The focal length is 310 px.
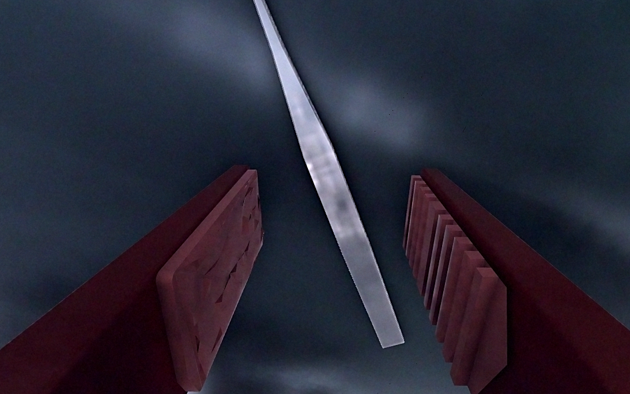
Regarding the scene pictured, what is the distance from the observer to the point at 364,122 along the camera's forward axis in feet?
0.273

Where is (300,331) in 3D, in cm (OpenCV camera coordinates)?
(-0.5, 5.0, 11.3)

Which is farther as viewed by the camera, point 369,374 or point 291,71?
point 369,374

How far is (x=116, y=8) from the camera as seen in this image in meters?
0.078

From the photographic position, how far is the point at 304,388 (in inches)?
4.90

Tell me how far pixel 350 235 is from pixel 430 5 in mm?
63

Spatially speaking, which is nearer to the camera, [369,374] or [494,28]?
[494,28]

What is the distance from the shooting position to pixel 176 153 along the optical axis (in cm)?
9.0

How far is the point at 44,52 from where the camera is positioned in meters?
0.083

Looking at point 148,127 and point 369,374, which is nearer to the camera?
point 148,127

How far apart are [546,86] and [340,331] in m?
0.099

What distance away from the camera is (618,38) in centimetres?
7.1

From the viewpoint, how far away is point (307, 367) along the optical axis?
12.0 centimetres

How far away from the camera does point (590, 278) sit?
0.097 m

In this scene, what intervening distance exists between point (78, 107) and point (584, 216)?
0.486ft

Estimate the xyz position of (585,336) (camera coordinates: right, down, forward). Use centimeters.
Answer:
(2.5, 1.3, 2.6)

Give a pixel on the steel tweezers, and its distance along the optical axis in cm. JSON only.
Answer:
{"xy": [383, 311], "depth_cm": 10.3}
